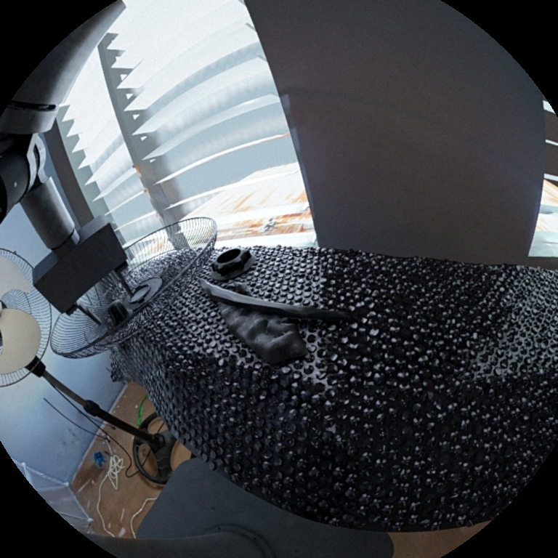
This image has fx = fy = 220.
Operator: Need depth of the dark grey lumpy mass at (x=267, y=339) from the camera.
Robot: around 219 mm
Operator: Ranking pixel (x=261, y=373) and the fan blades at (x=35, y=330) by distance from the camera, which comes out farther?
Robot: the fan blades at (x=35, y=330)
Operator: From the viewpoint of this shot, is pixel (x=237, y=386) under 400 mm away?
Robot: yep
Operator: Please tell me whether pixel (x=467, y=437) or pixel (x=292, y=306) is farther from the camera.
Robot: pixel (x=292, y=306)
Operator: How far back from the lens is pixel (x=451, y=357)?
Robot: around 147 mm
Operator: What's the depth to pixel (x=493, y=333)?
Robot: around 140 mm
Operator: What distance is pixel (x=519, y=300) from the camera at?
Robot: around 151 mm
Operator: How far would I have to move to get from the dark grey lumpy mass at (x=267, y=339) to pixel (x=451, y=357) in a straight line?
Robot: around 180 mm
